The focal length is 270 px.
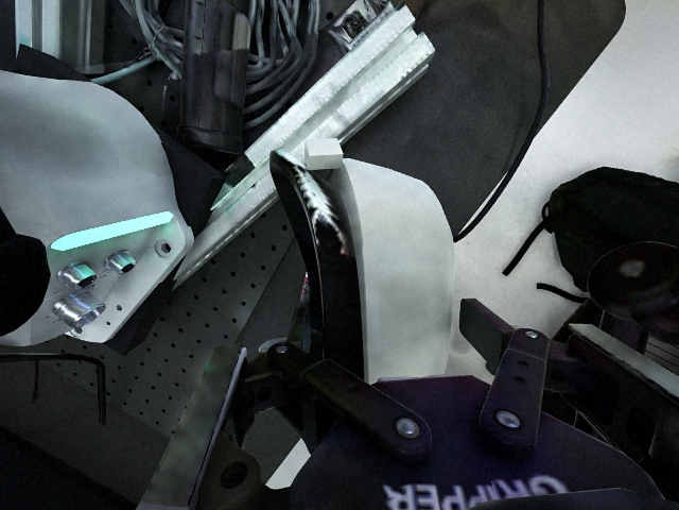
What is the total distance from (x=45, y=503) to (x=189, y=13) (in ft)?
2.10

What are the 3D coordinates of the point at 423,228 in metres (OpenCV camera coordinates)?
(0.041, -0.013, 0.131)

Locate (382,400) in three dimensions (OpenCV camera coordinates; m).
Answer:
(0.012, 0.040, 0.075)

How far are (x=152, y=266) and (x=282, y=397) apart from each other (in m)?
0.19

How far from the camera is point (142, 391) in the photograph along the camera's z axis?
0.35 metres

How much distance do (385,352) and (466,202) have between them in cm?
18.8

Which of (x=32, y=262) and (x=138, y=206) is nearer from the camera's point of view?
(x=32, y=262)

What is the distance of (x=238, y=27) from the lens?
8.00 inches

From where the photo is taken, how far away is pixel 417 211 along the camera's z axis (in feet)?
0.43

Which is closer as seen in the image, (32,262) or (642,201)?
(32,262)

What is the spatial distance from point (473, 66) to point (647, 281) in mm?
207

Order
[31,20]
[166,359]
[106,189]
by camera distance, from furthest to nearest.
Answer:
[166,359]
[31,20]
[106,189]

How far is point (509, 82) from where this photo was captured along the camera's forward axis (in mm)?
231

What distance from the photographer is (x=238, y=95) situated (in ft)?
0.72

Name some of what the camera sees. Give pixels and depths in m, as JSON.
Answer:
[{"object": "black cylinder", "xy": [204, 56], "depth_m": 0.206}, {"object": "grey cable", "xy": [273, 67], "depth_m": 0.221}]

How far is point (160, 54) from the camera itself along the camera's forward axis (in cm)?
22.4

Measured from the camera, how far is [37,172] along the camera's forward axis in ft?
0.45

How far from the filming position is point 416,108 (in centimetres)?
24.5
